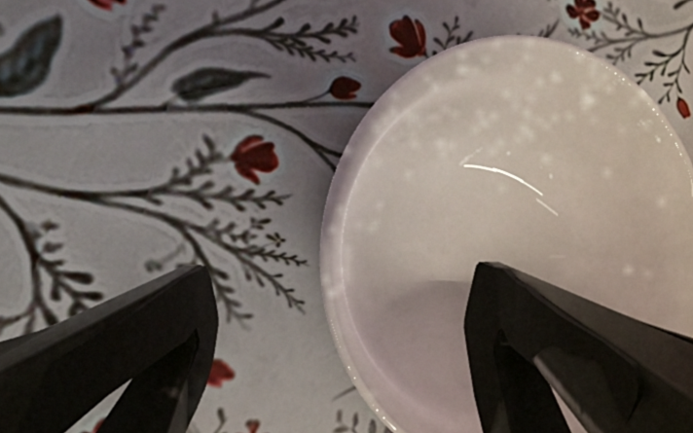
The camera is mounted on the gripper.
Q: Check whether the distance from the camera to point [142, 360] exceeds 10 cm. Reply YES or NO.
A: NO
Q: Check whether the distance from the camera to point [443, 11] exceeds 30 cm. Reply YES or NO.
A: NO
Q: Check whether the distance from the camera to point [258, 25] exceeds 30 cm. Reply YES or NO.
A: NO
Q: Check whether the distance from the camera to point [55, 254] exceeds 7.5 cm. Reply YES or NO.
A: YES
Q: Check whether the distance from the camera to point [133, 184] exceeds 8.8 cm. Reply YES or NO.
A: YES
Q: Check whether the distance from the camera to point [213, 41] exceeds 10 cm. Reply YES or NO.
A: YES
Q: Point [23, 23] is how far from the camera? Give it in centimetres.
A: approx. 15.1 cm
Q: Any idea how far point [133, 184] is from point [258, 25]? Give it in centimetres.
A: approx. 7.0 cm
